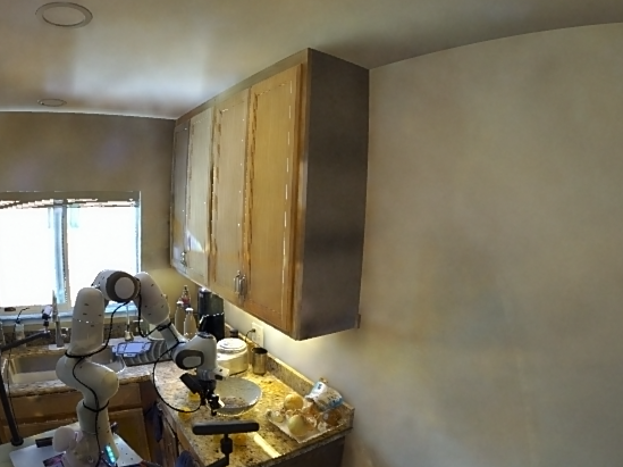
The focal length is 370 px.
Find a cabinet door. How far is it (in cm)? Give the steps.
Location: (261, 299)
Opposite edges: (265, 320), (276, 75)
Apparent size = √((276 - 265)² + (320 - 75)²) = 245 px
Physical size ≈ 94.3 cm
Depth = focal length · physical size / apparent size = 370 · 94.3 / 245 = 142.4 cm
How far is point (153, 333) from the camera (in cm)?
233.2
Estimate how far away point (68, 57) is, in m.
1.101
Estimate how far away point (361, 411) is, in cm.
143.7
